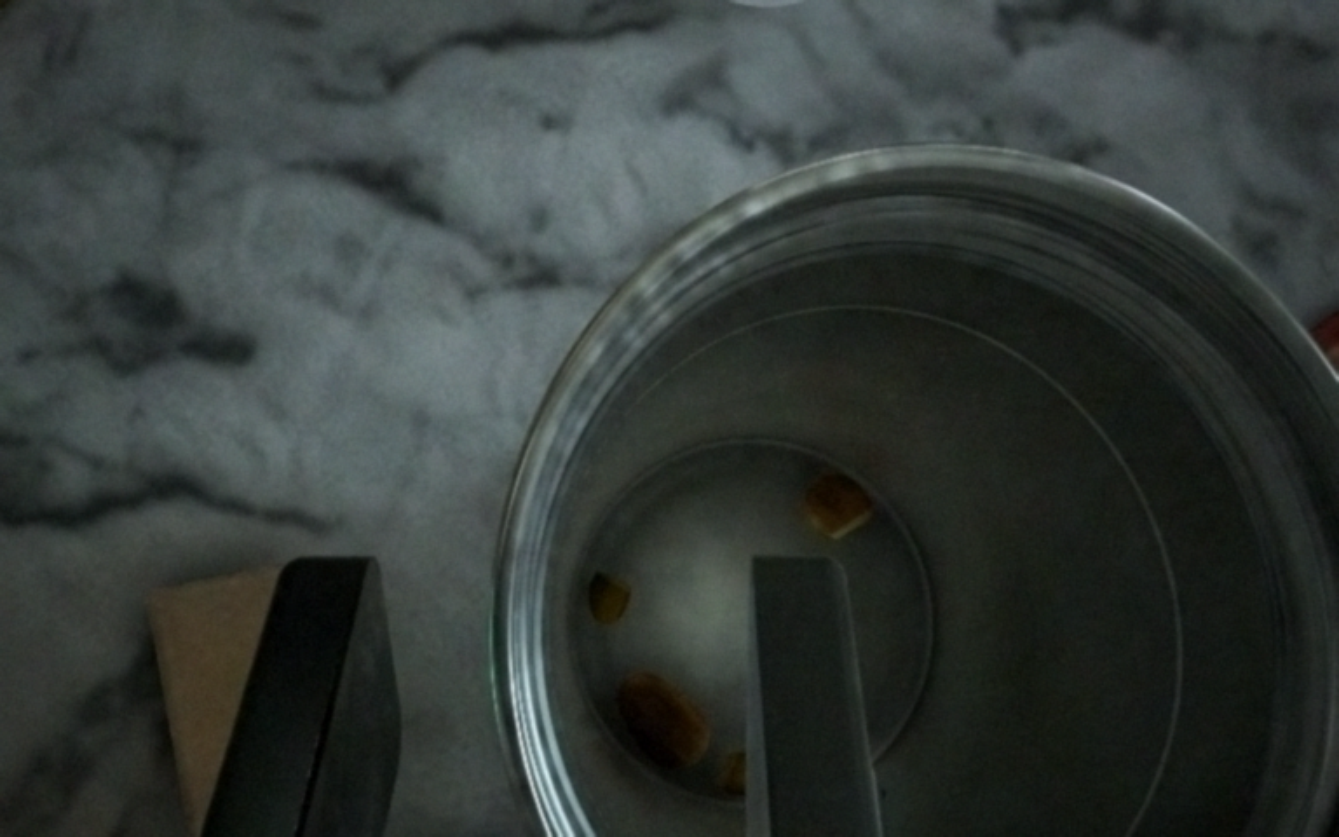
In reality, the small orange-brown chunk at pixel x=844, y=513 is 1.1 cm wide.
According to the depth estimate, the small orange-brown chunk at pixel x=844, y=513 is 26.8 cm from the camera.
